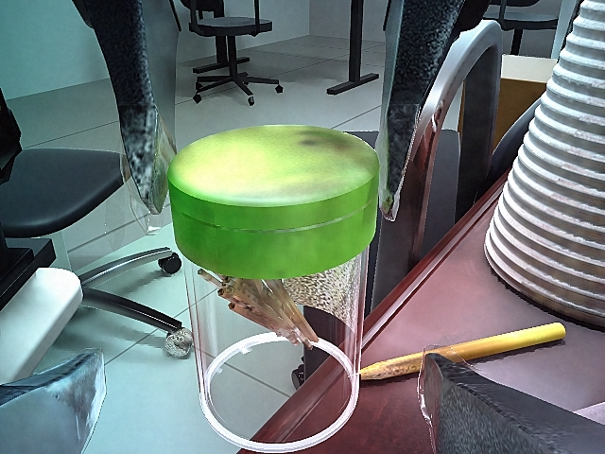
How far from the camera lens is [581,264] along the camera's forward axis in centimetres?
31.7

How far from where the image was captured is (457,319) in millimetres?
332

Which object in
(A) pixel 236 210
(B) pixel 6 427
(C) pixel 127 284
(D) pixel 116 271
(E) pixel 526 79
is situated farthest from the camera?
(C) pixel 127 284

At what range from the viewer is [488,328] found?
1.062 ft

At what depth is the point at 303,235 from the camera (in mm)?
108

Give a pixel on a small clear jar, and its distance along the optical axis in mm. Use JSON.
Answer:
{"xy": [296, 347], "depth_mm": 124}

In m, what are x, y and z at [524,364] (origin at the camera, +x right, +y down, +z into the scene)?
(0.123, 0.076, 0.296)

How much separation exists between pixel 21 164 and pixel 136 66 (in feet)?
4.456

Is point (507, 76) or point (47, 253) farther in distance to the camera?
point (507, 76)

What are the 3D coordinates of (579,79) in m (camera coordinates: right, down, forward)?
(0.158, -0.084, 0.305)

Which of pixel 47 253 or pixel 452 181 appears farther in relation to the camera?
pixel 452 181

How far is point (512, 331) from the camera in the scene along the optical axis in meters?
0.321

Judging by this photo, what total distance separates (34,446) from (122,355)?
52.73 inches

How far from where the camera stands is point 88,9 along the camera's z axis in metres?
0.119

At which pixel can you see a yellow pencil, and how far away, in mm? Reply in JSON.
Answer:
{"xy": [486, 344], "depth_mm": 297}

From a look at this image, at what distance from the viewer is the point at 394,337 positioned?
12.48 inches

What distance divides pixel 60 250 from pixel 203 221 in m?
1.351

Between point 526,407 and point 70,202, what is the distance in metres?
1.176

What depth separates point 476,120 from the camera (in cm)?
53.3
